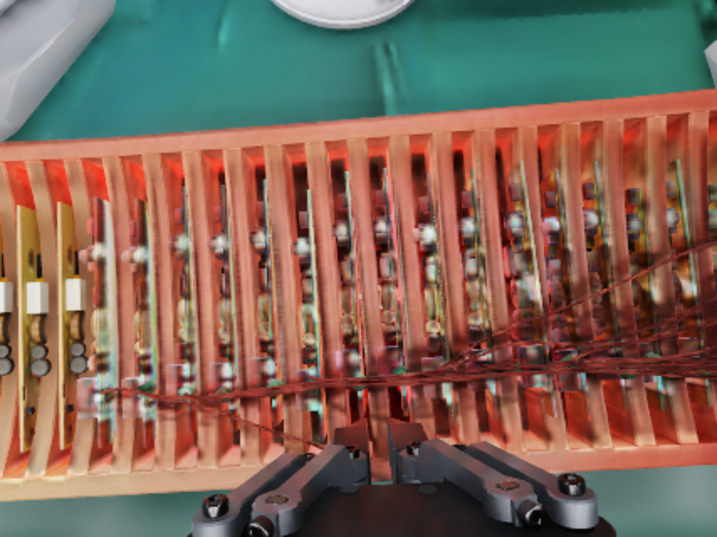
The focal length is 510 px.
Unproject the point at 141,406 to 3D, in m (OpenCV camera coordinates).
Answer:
(-0.089, 0.057, 0.207)

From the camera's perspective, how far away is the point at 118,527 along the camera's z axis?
0.273 metres

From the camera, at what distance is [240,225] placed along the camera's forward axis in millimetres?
215

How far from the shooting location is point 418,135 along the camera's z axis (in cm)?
21.0

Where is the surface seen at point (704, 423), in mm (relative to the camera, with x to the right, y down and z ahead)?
(146, 66, 215)

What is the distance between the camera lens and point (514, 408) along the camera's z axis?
206mm

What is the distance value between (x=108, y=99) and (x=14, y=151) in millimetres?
105

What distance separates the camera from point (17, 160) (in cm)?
21.9

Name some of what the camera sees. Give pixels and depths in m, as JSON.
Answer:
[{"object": "yellow circuit board", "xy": [68, 276], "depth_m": 0.217}]

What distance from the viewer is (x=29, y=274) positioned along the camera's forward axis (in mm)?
219

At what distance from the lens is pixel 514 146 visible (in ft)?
0.701

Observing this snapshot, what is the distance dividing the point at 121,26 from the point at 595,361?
32.9 centimetres

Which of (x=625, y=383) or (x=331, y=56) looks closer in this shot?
(x=625, y=383)

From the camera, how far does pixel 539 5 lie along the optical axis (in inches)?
12.63

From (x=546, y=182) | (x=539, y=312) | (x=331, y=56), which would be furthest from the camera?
(x=331, y=56)

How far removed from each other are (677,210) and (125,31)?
0.324 m

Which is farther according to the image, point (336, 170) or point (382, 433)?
point (336, 170)

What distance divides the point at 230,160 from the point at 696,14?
1.015 ft
